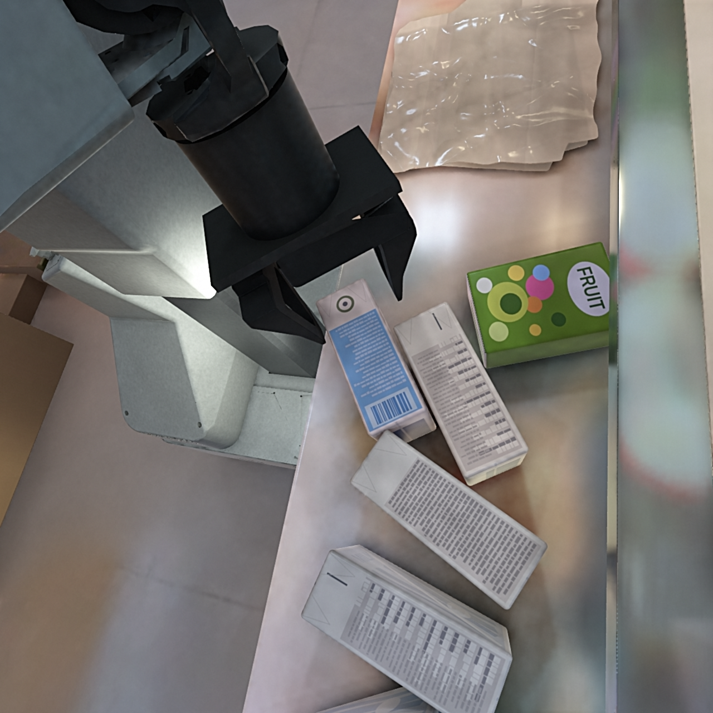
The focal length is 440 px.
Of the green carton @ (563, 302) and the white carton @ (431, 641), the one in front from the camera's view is the white carton.
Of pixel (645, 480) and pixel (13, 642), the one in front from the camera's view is pixel (645, 480).
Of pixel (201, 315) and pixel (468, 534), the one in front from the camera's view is pixel (468, 534).
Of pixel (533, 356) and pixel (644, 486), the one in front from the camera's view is pixel (644, 486).
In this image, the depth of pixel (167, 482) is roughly 48.9 inches.
